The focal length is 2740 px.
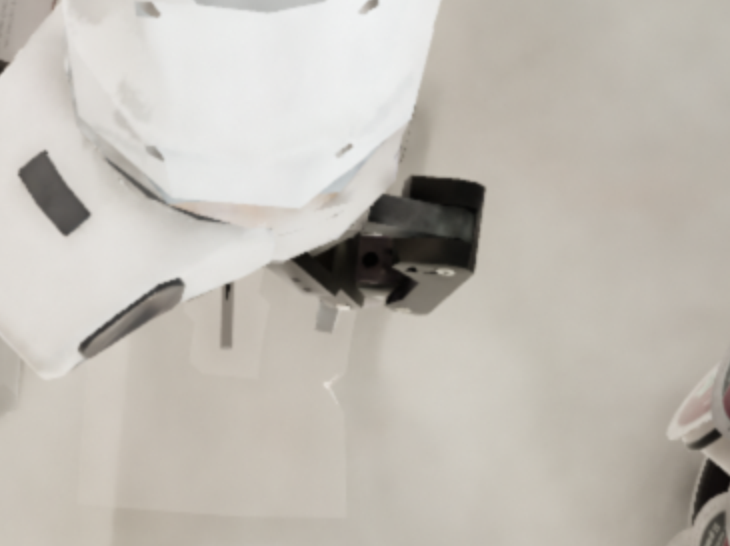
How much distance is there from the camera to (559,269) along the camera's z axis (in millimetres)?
899

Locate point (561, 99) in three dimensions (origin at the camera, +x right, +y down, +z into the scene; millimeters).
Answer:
(65, -58, 914)

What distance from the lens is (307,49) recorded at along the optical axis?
1.825 feet

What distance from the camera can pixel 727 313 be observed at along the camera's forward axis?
89.8 cm

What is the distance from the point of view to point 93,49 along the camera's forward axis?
1.954ft

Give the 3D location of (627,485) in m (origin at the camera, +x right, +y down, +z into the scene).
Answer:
(0.084, 0.068, 0.881)

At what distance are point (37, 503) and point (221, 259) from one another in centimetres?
23.3

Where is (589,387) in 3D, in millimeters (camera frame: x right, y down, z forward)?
(73, 37, 889)

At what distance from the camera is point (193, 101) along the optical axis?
581 mm

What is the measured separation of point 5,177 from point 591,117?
300 mm

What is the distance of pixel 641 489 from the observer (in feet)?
2.892

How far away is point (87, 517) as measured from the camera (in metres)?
0.869

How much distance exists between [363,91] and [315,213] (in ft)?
0.230

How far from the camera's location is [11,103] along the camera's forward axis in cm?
66.4

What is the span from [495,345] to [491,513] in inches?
2.17

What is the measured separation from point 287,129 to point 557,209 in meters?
0.321

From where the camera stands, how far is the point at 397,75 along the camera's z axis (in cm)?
60.1
